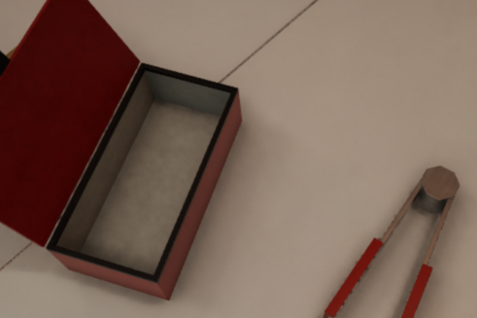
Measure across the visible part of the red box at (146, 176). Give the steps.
True size ≈ 12.3 cm
Edges: (104, 280), (188, 74)
Apparent size = √((188 - 104)² + (280 - 74)²) = 222 px
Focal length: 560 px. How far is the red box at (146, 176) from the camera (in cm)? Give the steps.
Distance from the camera = focal length × true size / apparent size = 560 × 12.3 / 222 = 31.0 cm
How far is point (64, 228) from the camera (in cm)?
27.7
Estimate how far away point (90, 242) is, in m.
0.303
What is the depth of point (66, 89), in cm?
27.3
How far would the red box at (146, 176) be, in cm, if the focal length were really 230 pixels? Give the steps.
Distance from the camera = focal length × true size / apparent size = 230 × 12.3 / 222 = 12.7 cm
